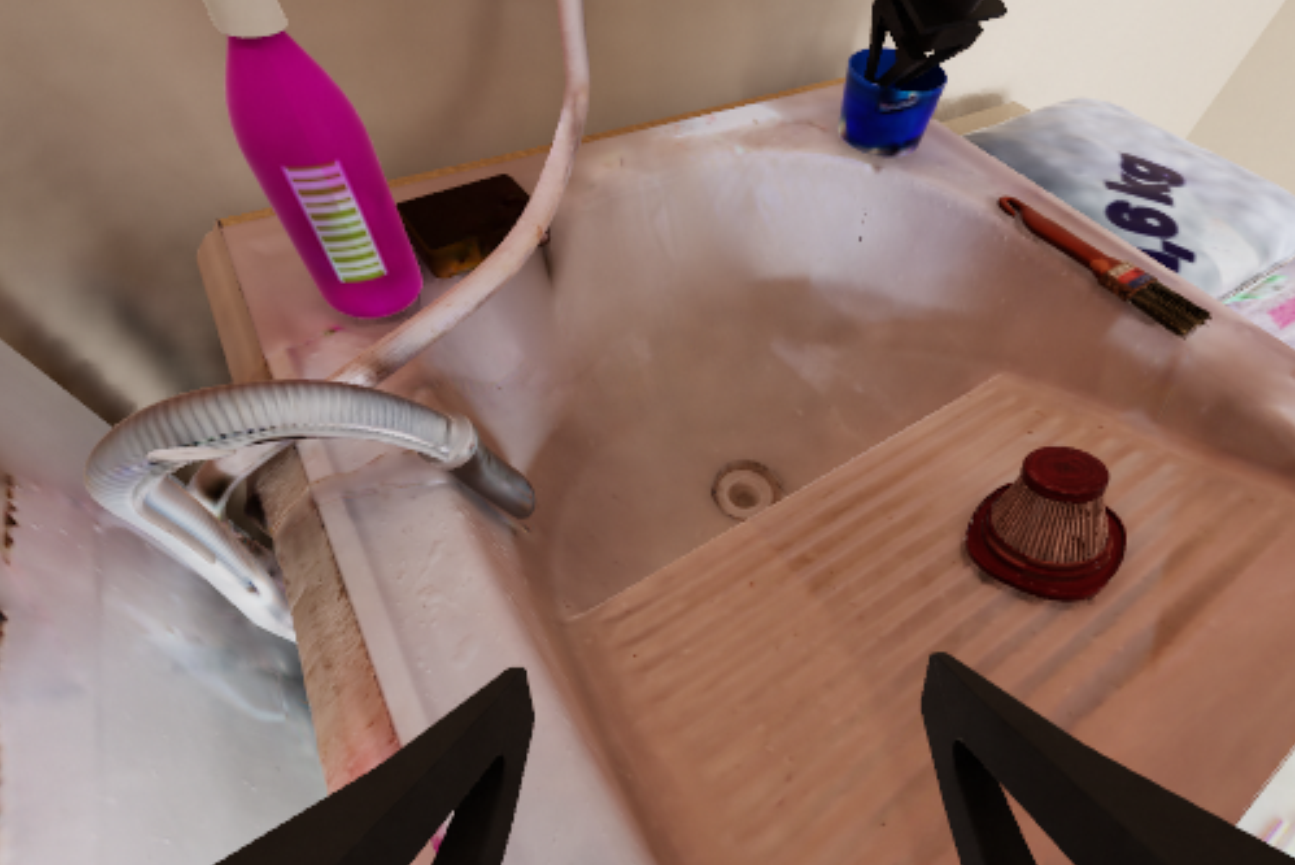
| the magenta bottle located at (x=328, y=183) width | 0.065 metres. |
| depth at the magenta bottle located at (x=328, y=183) | 0.316 metres. |
| the blue tub located at (x=875, y=123) distance to camera | 0.547 metres. |
| the red cone filter located at (x=1034, y=515) est. width | 0.088 metres. |
| measured depth of the pale pink hose located at (x=445, y=315) | 0.341 metres. |
